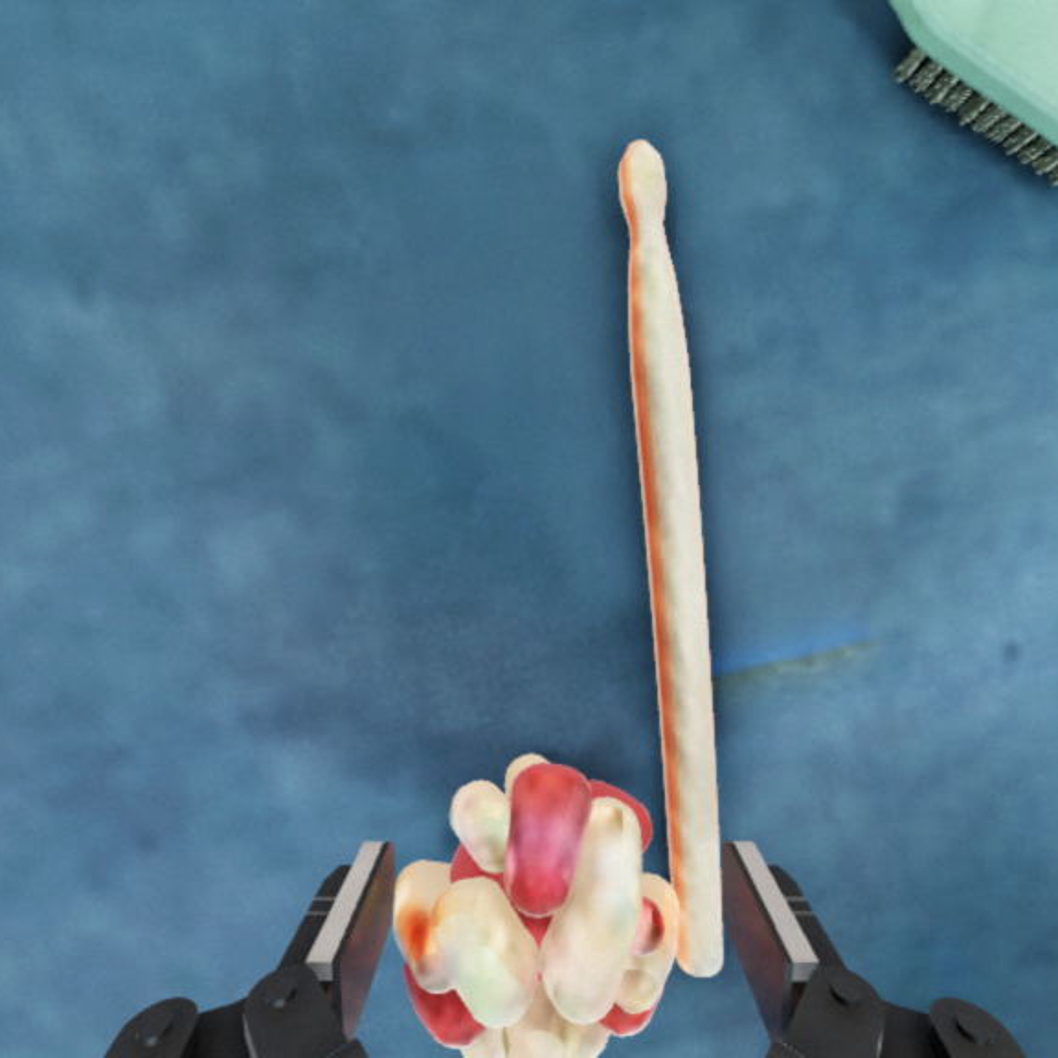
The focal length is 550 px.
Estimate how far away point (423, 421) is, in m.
0.16
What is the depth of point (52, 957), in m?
0.18
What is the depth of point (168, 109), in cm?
15.1
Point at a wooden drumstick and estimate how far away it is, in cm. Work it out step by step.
Position in the image: (695, 805)
Opposite edges: (642, 139), (707, 977)
Size in pixels = sqrt((707 - 642)^2 + (977 - 139)^2) = 841 px
True size ≈ 23.6 cm
Depth = focal length * true size / size in pixels = 550 * 23.6 / 841 = 15.4 cm
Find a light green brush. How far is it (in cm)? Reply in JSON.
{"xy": [1051, 52], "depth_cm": 13.2}
